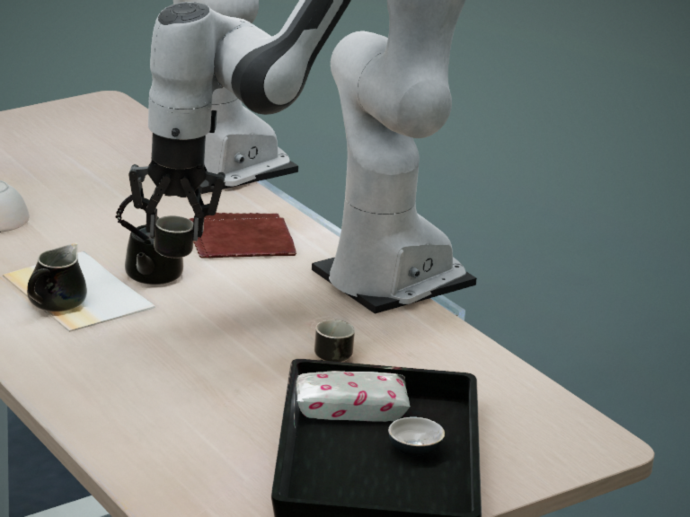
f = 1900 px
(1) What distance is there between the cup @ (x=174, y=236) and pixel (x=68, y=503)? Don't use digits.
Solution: One hundred forty-one centimetres
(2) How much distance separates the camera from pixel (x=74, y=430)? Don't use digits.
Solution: Two hundred fifty-seven centimetres
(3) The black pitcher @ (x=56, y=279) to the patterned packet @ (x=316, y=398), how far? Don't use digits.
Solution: Forty-eight centimetres
